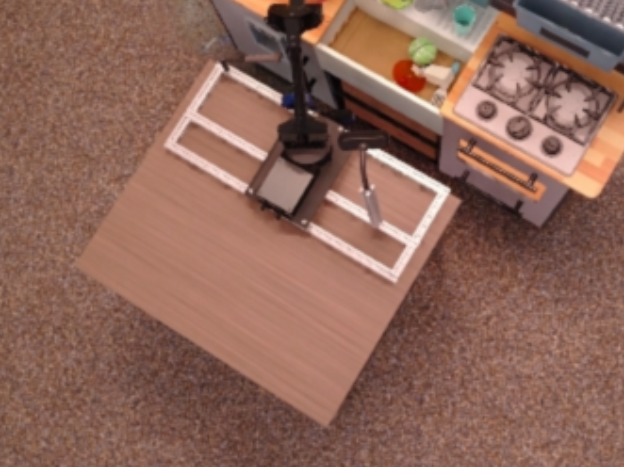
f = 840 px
<question>Looking at this photo, what's the depth of the surface at x=255, y=193 (meters)?</question>
<answer>Around 1.8 m</answer>
<question>Would you say the oven door at x=494, y=168 or the surface at x=589, y=326 is farther from the camera?</question>
<answer>The surface at x=589, y=326</answer>
<question>The surface at x=149, y=304 further away than the surface at x=53, y=411?</question>
<answer>No</answer>
<question>What distance is the surface at x=238, y=193 from the camera at (meters)?</question>
<answer>Around 1.9 m</answer>
<question>The surface at x=359, y=185 — depth (meters)?</question>
<answer>Around 1.8 m</answer>
<question>i need the depth for the surface at x=289, y=221
I need it in meters.</question>
<answer>Around 1.8 m</answer>
